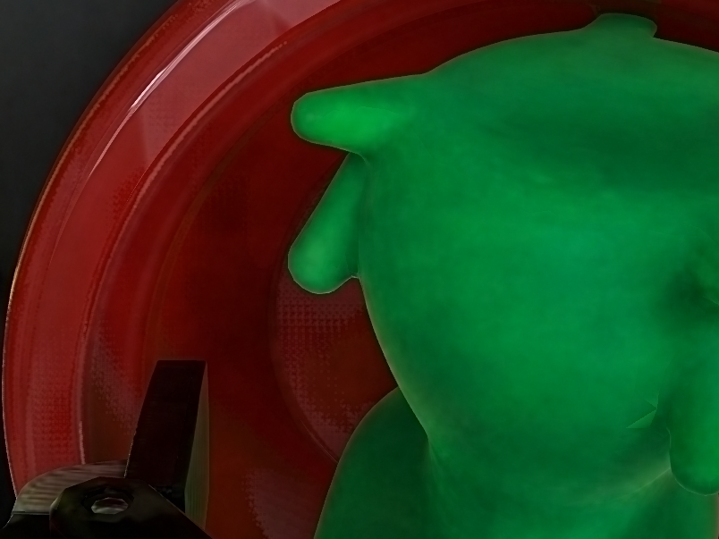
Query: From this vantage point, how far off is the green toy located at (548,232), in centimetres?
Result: about 13.5 centimetres
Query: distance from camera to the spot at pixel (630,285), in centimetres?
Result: about 13.4 centimetres
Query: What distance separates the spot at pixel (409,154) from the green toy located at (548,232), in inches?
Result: about 0.9 inches
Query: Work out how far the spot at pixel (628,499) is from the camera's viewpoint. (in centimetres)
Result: about 16.9 centimetres
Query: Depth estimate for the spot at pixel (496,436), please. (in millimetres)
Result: about 148 millimetres
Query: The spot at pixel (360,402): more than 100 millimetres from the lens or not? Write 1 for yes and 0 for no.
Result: 1
